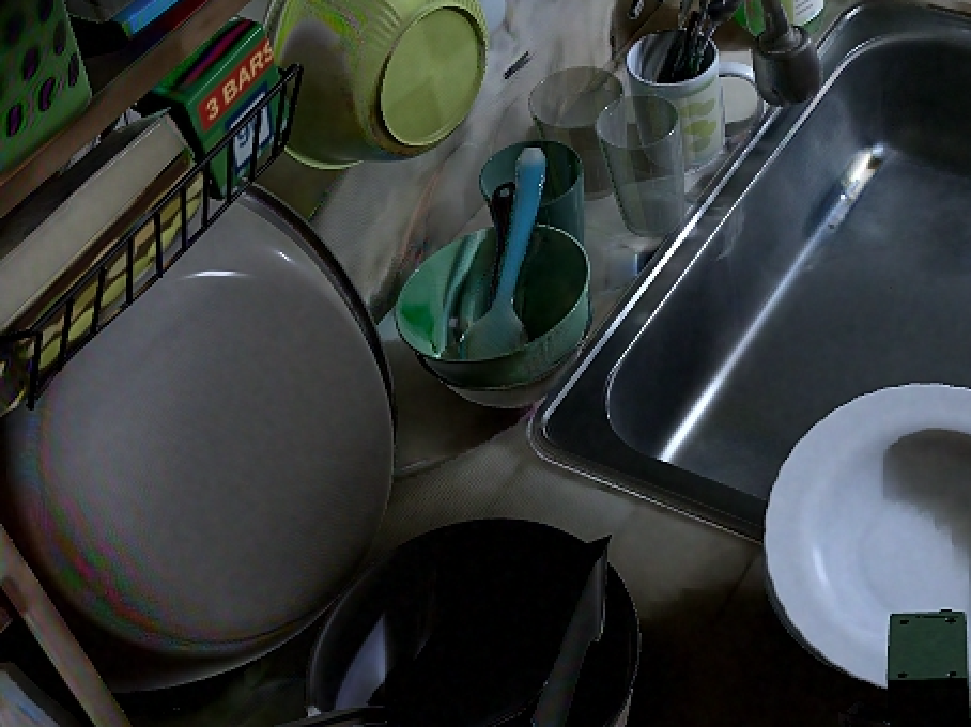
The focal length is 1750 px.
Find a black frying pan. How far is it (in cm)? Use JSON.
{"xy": [469, 681], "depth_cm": 109.8}
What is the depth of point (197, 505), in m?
1.089
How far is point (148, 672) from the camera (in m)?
1.103
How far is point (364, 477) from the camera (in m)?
1.167
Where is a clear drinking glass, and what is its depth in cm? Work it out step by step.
Pixel: (621, 129)
Edges: (634, 94), (648, 236)
Apparent size = √((648 − 634)² + (236 − 94)²) = 143 px
Real size ≈ 12.3 cm
Distance = focal length × real size / apparent size = 1750 × 12.3 / 143 = 150.5 cm
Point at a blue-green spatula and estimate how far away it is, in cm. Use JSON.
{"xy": [531, 165], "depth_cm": 140.1}
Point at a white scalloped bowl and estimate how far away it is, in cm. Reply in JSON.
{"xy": [880, 542], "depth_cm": 114.3}
